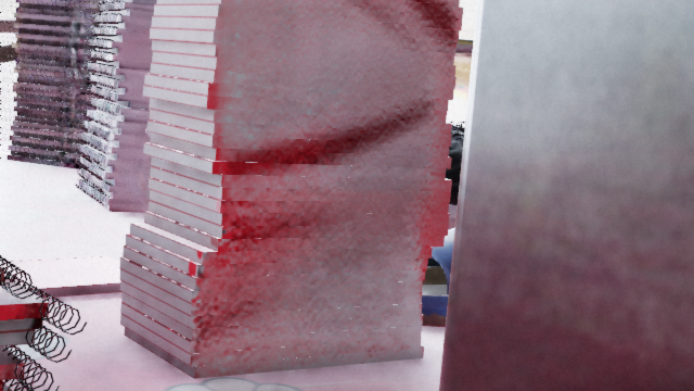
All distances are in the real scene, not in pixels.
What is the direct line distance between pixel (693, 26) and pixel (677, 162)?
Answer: 28 mm.
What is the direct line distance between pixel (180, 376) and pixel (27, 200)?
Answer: 553 mm.
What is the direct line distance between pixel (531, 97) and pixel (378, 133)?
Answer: 270 mm.
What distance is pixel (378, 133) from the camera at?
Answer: 548 mm.
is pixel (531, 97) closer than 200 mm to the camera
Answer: No.
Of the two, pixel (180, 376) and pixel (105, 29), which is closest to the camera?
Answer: Pixel (180, 376).
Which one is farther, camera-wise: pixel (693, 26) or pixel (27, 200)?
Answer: Pixel (27, 200).
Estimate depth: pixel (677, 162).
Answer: 240 mm.
